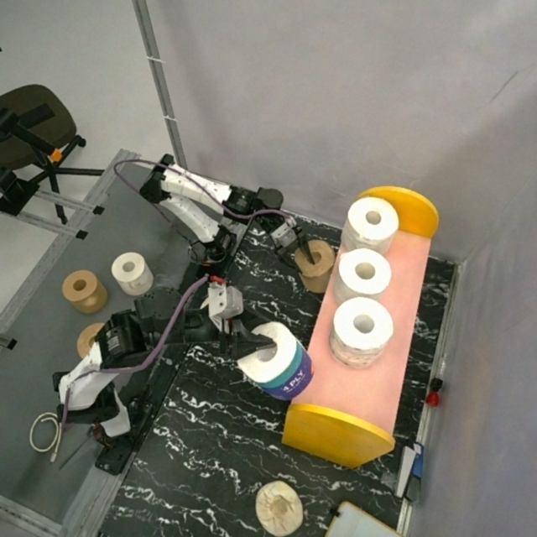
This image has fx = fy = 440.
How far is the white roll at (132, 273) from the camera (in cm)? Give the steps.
Real size: about 13.9 cm
Endpoints: (120, 255), (145, 291)
Size in the image = sqrt((145 - 120)^2 + (291 - 255)^2) = 44 px
Depth = focal length * real size / size in the image = 440 * 13.9 / 44 = 139.0 cm
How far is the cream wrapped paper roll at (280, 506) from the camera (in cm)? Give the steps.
Real size: about 10.6 cm
Endpoints: (258, 518), (299, 498)
Size in the image = sqrt((299 - 258)^2 + (518 - 498)^2) = 46 px
Depth = focal length * real size / size in the image = 440 * 10.6 / 46 = 101.4 cm
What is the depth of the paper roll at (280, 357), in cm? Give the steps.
Real size: about 10.3 cm
Endpoints: (255, 383), (298, 340)
Size in the image = sqrt((298 - 255)^2 + (383 - 340)^2) = 61 px
Depth = focal length * real size / size in the image = 440 * 10.3 / 61 = 74.3 cm
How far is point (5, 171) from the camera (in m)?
1.520
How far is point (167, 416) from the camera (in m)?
1.250
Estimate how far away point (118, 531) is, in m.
1.117
